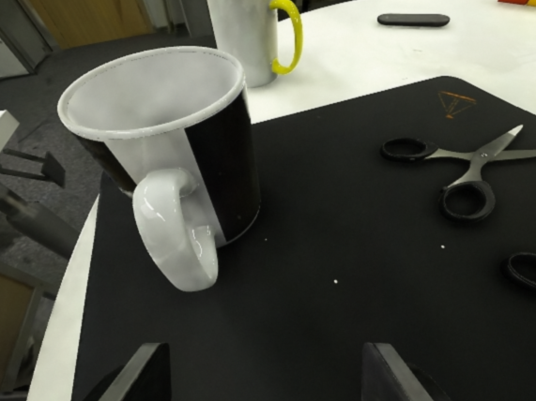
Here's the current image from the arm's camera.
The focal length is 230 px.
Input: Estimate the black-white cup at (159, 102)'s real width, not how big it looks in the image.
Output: 7.6 cm
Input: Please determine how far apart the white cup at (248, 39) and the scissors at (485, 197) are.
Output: 28.1 cm
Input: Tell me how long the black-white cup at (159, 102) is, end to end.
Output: 12.9 cm
